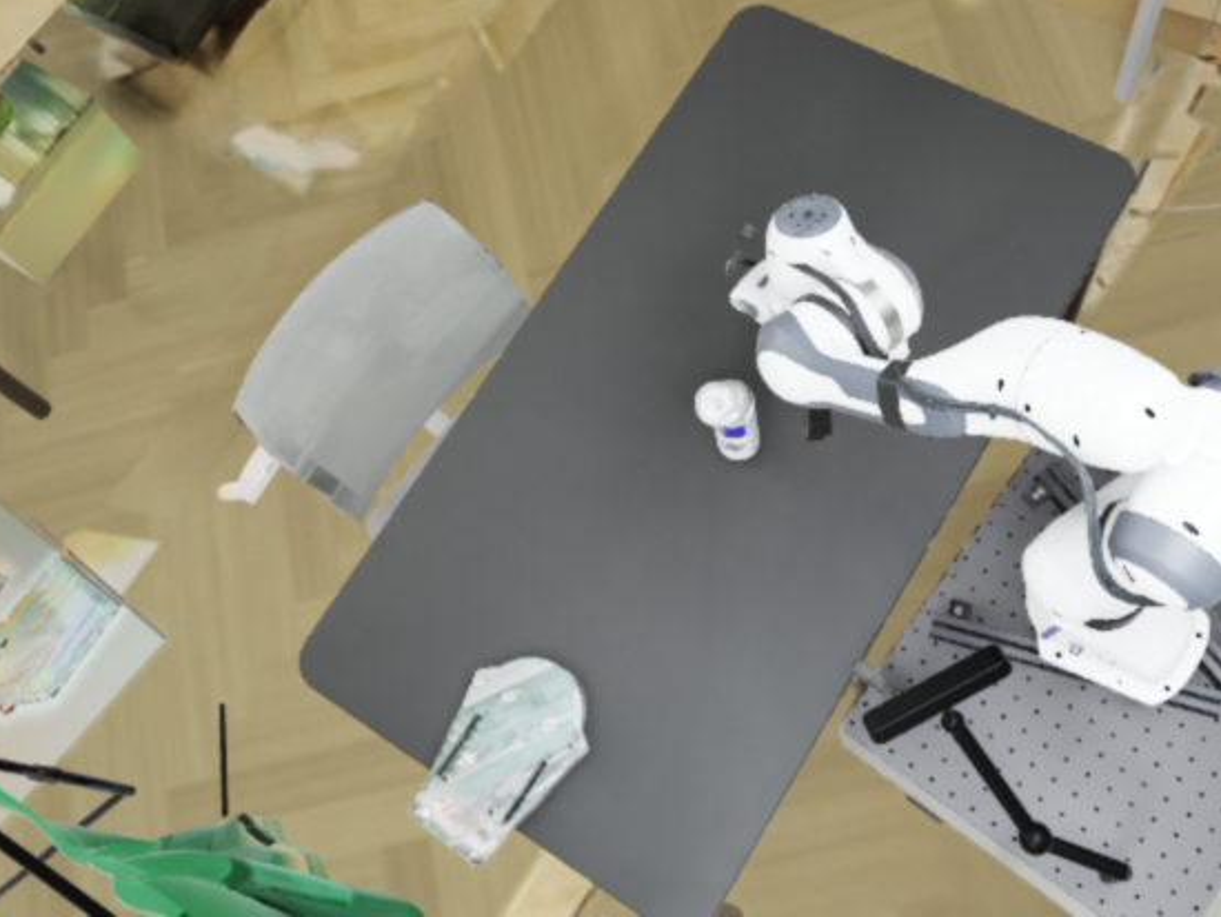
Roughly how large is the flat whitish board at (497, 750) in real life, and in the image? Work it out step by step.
Physical size ≈ 28.0 cm
Opposite edges: (426, 829), (568, 672)
Size in pixels = √((568 − 426)² + (829 − 672)²) = 212 px
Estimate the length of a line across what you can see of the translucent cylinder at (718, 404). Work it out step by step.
Physical size ≈ 7.4 cm
Opposite edges: (694, 404), (750, 404)
Size in pixels = 750 − 694 = 56 px
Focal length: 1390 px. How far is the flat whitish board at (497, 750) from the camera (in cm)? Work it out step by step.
Distance from the camera = focal length × physical size ÷ size in pixels = 1390 × 28.0 ÷ 212 = 183.6 cm
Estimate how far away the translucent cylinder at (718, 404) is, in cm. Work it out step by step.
Distance from the camera = focal length × physical size ÷ size in pixels = 1390 × 7.4 ÷ 56 = 183.7 cm
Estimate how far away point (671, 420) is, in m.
2.04
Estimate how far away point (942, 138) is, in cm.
213.2
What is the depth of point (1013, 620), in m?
1.83
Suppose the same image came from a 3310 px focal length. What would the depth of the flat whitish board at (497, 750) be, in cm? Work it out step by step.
Distance from the camera = focal length × physical size ÷ size in pixels = 3310 × 28.0 ÷ 212 = 437.2 cm
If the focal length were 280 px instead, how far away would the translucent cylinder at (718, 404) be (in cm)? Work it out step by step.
Distance from the camera = focal length × physical size ÷ size in pixels = 280 × 7.4 ÷ 56 = 37.0 cm
